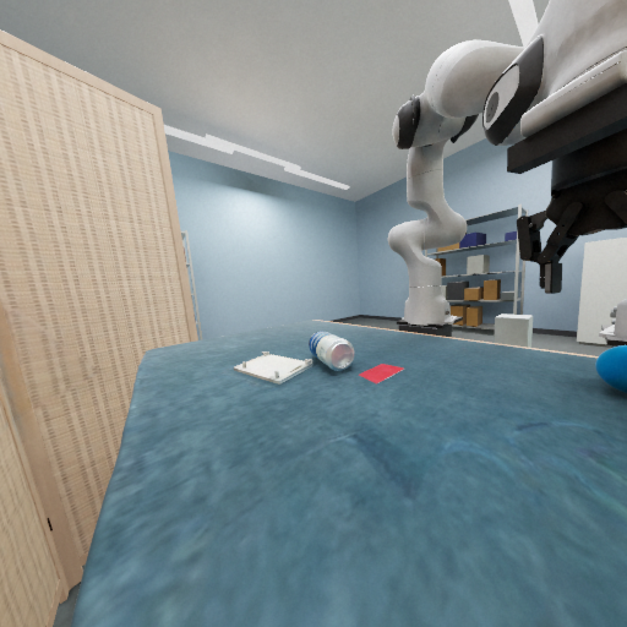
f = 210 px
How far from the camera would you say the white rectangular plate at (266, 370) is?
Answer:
Looks like 43.2 cm.
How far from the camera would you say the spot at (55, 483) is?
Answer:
Looks like 64.1 cm.
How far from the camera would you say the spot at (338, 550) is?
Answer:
Looks like 13.5 cm.
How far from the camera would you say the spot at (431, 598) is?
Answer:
Looks like 11.2 cm.
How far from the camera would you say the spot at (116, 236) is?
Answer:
Looks like 71.8 cm.
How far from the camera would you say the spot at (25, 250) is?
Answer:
Looks like 58.0 cm.
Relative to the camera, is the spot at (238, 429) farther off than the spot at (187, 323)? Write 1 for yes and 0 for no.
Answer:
0
